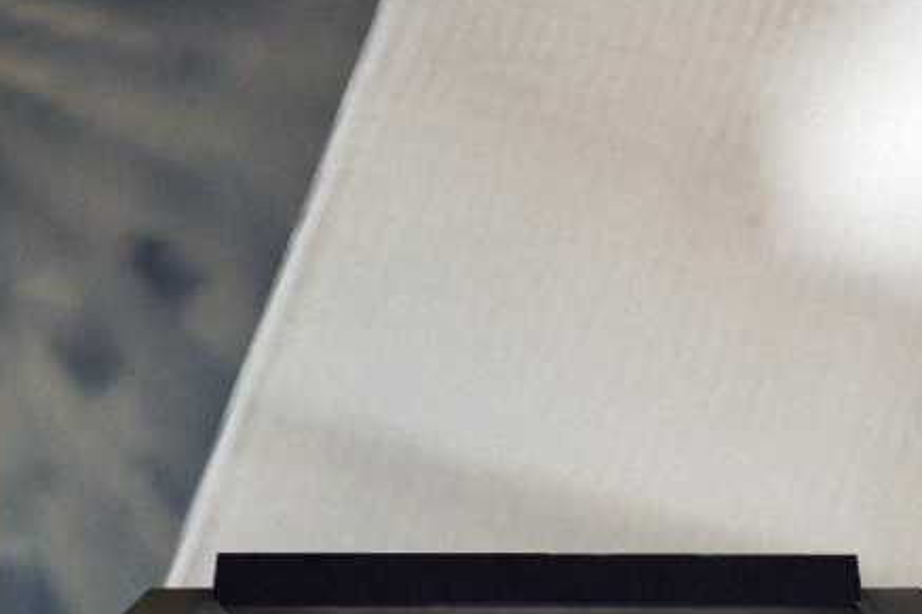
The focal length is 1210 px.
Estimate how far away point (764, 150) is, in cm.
13.4
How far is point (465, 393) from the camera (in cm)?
13.2
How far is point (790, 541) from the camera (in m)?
0.131
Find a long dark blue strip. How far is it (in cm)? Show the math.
Location: (697, 587)
Edges: (213, 585), (860, 585)
Size in pixels = 860 - 213 = 647 px
Real size ≈ 5.2 cm
Distance from the camera = focal length * real size / size in pixels = 1210 * 5.2 / 647 = 9.7 cm
